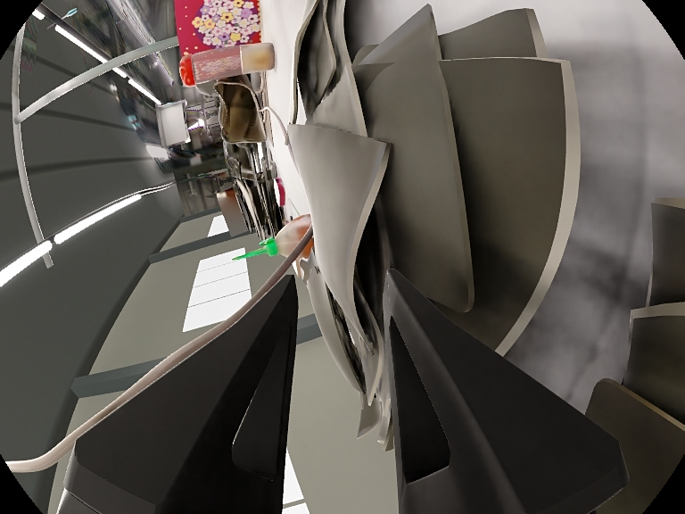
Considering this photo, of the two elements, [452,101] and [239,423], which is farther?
[452,101]

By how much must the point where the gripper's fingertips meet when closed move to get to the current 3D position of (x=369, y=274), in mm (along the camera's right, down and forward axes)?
(16, 0, 60)

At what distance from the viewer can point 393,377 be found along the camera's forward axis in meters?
0.071

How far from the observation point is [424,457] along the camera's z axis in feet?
0.187

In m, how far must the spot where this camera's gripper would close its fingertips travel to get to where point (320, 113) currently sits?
0.132

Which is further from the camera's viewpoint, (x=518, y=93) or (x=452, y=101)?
(x=452, y=101)

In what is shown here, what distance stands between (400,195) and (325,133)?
0.061 meters

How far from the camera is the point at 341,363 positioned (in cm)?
25.8

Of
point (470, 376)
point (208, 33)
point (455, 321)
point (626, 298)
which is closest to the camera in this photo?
point (470, 376)

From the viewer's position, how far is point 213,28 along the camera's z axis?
1.385ft

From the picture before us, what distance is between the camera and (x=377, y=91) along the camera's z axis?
0.105m

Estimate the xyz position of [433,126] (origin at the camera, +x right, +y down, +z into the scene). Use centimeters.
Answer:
(2.9, -4.2, 7.7)

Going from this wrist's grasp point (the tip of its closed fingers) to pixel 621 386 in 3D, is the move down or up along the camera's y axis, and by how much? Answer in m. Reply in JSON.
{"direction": "down", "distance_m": 0.034}

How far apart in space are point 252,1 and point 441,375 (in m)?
0.763

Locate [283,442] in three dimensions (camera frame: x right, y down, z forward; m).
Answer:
(-0.017, 0.054, 0.065)

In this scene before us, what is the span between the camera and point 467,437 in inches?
1.07

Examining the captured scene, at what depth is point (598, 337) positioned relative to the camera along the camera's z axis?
6.9 cm

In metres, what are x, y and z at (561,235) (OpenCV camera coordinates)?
(0.053, -0.005, 0.051)

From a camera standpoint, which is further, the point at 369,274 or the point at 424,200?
the point at 369,274

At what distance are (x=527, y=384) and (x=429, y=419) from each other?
4.1 centimetres

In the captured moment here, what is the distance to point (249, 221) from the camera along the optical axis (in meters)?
0.887

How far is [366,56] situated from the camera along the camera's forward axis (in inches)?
4.44

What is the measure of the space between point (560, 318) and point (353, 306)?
0.099 m

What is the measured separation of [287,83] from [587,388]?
502 millimetres

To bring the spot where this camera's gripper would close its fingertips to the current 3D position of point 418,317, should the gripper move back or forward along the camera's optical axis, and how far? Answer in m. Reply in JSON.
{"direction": "back", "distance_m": 0.036}

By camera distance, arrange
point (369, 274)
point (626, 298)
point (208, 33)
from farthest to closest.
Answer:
point (208, 33), point (369, 274), point (626, 298)

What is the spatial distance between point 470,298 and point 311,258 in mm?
266
